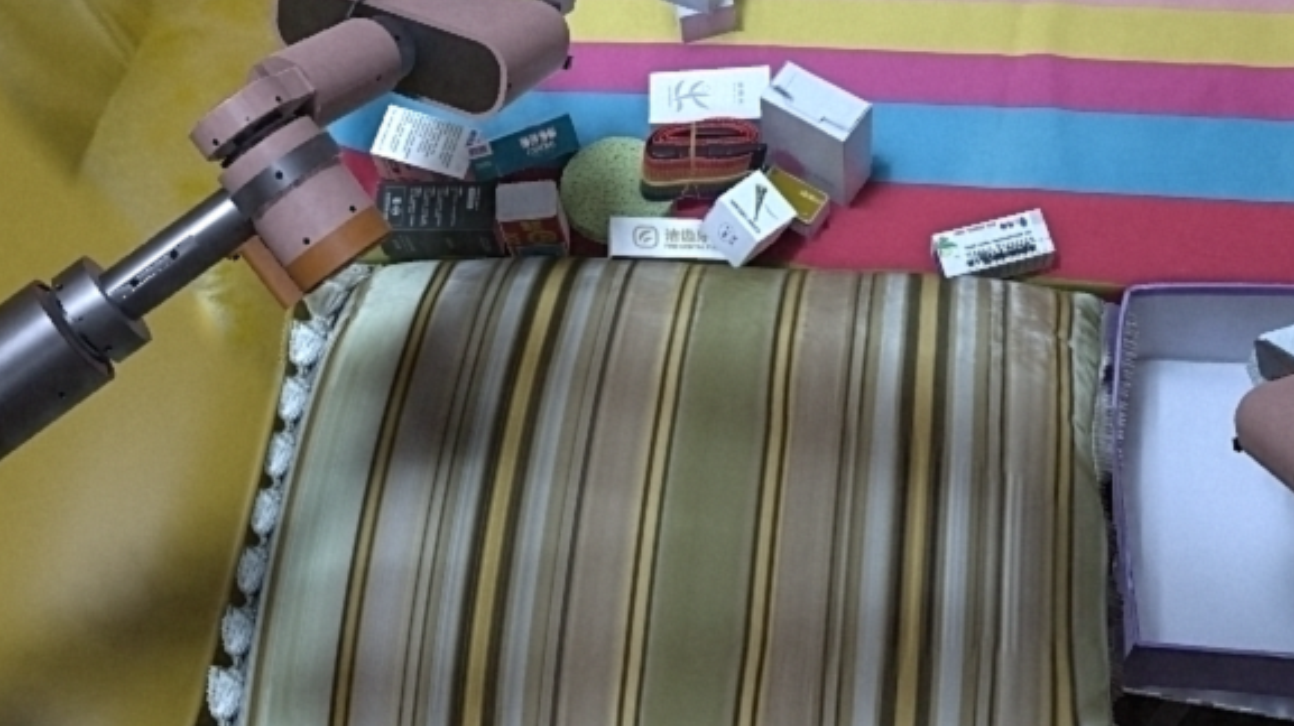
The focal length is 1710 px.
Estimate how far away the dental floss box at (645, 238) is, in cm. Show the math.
Physical span: about 7.0 cm
Edges: (607, 236), (713, 242)
Span in the image = sqrt((713 - 607)^2 + (242 - 236)^2) = 106 px
Depth = focal length * physical span / span in the image = 1710 * 7.0 / 106 = 112.9 cm
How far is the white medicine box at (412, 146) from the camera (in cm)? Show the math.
Physical span: about 6.5 cm
Edges: (377, 138), (468, 161)
Span in the image = sqrt((468 - 377)^2 + (161 - 138)^2) = 94 px
Depth = focal length * physical span / span in the image = 1710 * 6.5 / 94 = 118.2 cm
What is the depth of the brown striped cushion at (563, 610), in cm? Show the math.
Physical span: about 52.0 cm
Edges: (244, 595), (1109, 637)
Span in the image = sqrt((1109 - 244)^2 + (637 - 595)^2) = 866 px
Depth = focal length * physical span / span in the image = 1710 * 52.0 / 866 = 102.7 cm
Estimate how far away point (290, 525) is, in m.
1.066
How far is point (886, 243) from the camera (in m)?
1.141
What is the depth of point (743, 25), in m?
1.221
